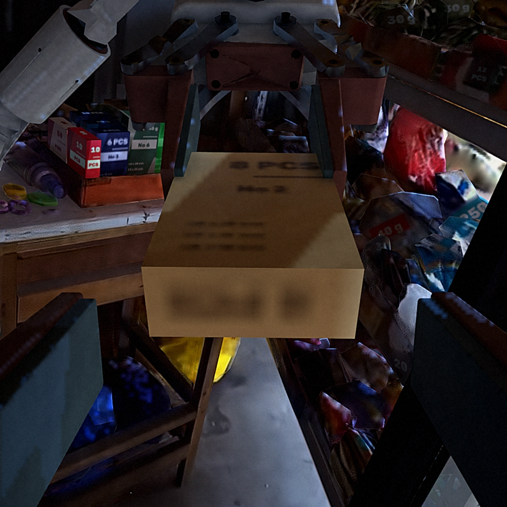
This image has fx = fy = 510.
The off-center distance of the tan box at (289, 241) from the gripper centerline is 0.9 centimeters to the right.
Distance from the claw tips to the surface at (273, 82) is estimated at 16.9 centimeters.
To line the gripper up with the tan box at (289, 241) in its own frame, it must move 1.2 centimeters up.
